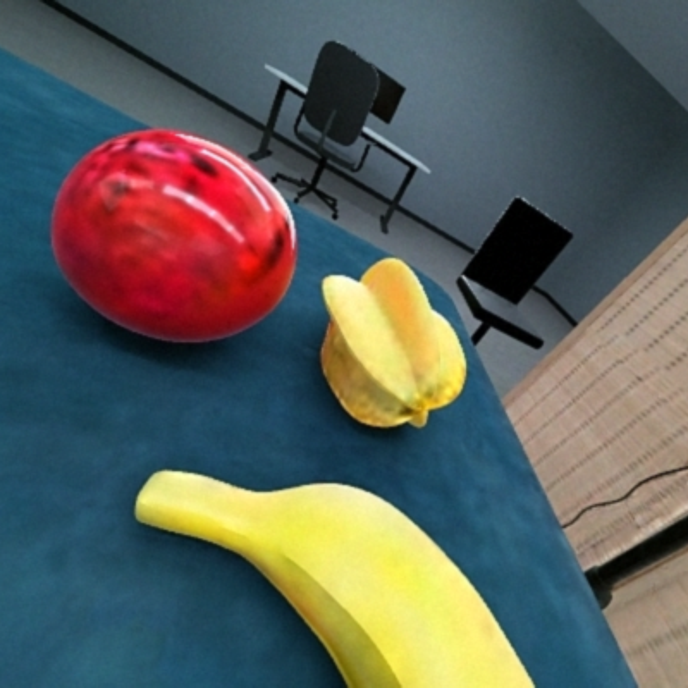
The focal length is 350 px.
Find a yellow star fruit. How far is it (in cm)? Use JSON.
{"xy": [399, 367], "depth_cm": 14.1}
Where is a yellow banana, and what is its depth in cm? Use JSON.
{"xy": [396, 602], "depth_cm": 7.8}
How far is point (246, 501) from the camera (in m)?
0.092
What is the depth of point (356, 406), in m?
0.155
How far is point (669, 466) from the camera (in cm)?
60.5
